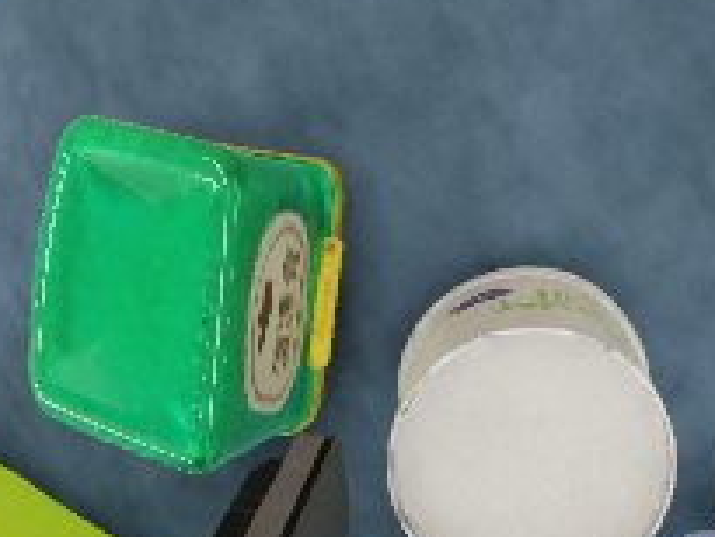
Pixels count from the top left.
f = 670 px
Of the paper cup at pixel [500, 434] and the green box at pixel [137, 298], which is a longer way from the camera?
the green box
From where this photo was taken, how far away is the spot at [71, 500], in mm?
approx. 246 mm
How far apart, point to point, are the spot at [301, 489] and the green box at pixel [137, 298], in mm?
approx. 78 mm
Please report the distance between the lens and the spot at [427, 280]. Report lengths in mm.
approx. 215 mm
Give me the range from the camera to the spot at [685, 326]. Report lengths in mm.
approx. 197 mm
